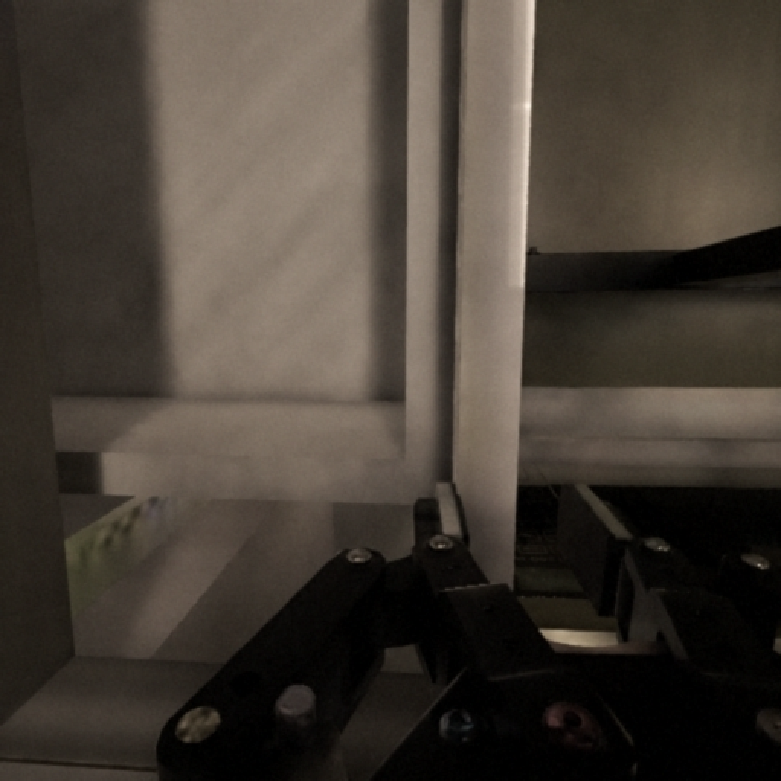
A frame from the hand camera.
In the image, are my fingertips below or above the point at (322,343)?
The fingertips appear below the point at (322,343) in the image.

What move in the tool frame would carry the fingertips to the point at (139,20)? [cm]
The TCP reaches the point at (139,20) after a tool-frame translation of 17.2cm left, 20.2cm up and 16.1cm forward.

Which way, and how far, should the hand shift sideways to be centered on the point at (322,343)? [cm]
7.7cm left to line up with the point at (322,343).

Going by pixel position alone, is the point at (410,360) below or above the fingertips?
The point at (410,360) appears above the fingertips in the frame.

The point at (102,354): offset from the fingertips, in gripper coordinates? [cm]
In the end effector's own frame, reaching the point at (102,354) takes a move of 20.7cm left, 2.5cm up and 14.9cm forward.

